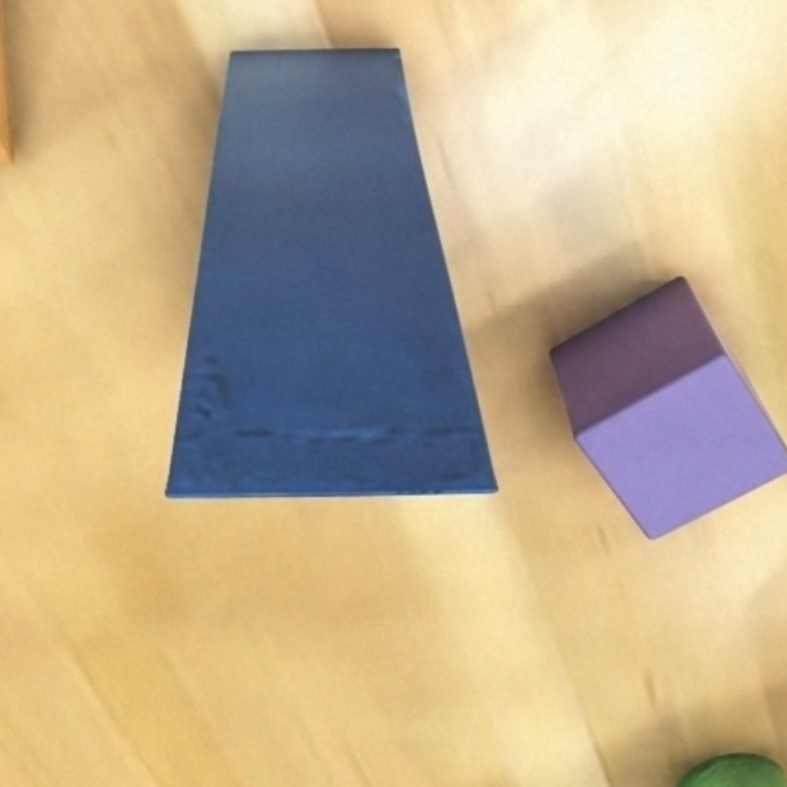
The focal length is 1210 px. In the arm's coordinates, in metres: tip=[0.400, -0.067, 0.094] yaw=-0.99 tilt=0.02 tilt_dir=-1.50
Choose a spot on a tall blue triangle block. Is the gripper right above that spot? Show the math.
Tall blue triangle block: pixel (308, 185)
Going straight down, the gripper lands at: (334, 431)
Error right in the image ≈ -0.003 m
Error up in the image ≈ 0.019 m
Image right, in the arm's axes = (cos(yaw), sin(yaw)) = (cos(-0.99), sin(-0.99)) = (0.549, -0.836)
Image up, in the arm's axes = (-sin(yaw), cos(yaw)) = (0.836, 0.549)
Move = error right × image right + error up × image up = -0.003 × (0.549, -0.836) + 0.019 × (0.836, 0.549) = (0.014, 0.013) m
Goal = tip + move = (0.400, -0.067) + (0.014, 0.013) = (0.414, -0.054) m
Distance to move = √(0.014² + 0.013²) = 0.019 m
Lined up (within 0.02 m)? 0.019 < 0.02, so yes
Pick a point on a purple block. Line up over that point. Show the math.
Purple block: pixel (656, 385)
Going straight down, the gripper lands at: (334, 431)
Error right in the image ≈ 0.071 m
Error up in the image ≈ -0.042 m (measured parallel to the ground, though from here the point appears above the landing spot)
Image right, in the arm's axes = (cos(yaw), sin(yaw)) = (cos(-0.99), sin(-0.99)) = (0.549, -0.836)
Image up, in the arm's axes = (-sin(yaw), cos(yaw)) = (0.836, 0.549)
Move = error right × image right + error up × image up = 0.071 × (0.549, -0.836) + (-0.042) × (0.836, 0.549) = (0.004, -0.082) m
Goal = tip + move = (0.400, -0.067) + (0.004, -0.082) = (0.404, -0.149) m
Distance to move = √(0.004² + (-0.082)²) = 0.082 m
Already lined up (within 0.02 m)? 0.082 ≥ 0.02, so no
